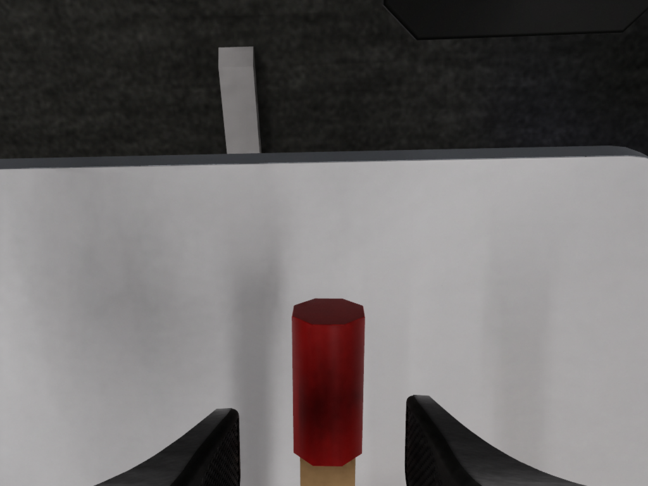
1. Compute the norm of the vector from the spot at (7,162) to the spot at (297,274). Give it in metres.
~0.145 m
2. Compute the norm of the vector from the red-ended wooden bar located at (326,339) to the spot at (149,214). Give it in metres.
~0.131 m
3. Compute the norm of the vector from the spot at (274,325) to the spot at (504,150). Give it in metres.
~0.139 m
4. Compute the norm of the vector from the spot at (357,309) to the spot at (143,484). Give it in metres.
~0.087 m
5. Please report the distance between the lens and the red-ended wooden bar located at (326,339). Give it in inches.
~6.3 in
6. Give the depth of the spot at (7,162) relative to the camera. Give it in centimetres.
~25.6 cm
